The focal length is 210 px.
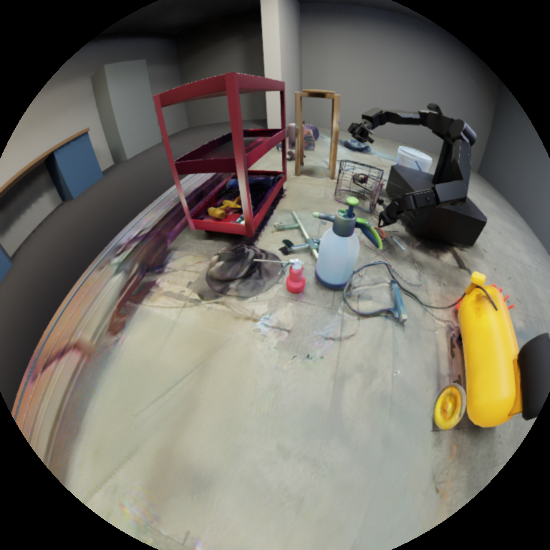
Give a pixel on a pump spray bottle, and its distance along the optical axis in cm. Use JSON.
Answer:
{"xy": [331, 261], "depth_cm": 67.0}

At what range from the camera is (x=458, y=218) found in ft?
2.618

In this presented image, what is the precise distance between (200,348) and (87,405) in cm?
58.0

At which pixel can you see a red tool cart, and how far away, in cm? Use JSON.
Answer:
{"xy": [240, 147], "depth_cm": 59.1}

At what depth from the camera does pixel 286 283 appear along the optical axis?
76.6 cm

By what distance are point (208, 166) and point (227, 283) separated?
0.464m

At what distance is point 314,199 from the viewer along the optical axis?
4.075ft

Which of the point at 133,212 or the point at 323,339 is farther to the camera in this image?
the point at 133,212

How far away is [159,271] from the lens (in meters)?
0.884

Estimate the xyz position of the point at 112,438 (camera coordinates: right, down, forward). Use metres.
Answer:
(-0.562, 0.567, 0.387)

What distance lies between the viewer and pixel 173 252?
968mm

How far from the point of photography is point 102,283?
666 mm

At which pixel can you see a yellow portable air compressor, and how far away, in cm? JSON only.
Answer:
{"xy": [497, 344], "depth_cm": 31.8}

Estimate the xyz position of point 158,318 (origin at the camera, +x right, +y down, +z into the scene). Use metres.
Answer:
(-0.464, 0.173, 0.718)

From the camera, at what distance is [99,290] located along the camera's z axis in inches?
25.53

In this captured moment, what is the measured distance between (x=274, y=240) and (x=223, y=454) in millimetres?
899

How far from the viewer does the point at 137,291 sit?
0.811m

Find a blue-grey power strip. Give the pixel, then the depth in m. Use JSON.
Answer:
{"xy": [398, 314], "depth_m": 0.671}

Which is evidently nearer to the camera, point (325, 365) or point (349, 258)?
point (325, 365)

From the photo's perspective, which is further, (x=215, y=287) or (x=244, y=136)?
(x=244, y=136)

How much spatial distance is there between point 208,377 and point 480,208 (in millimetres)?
2771
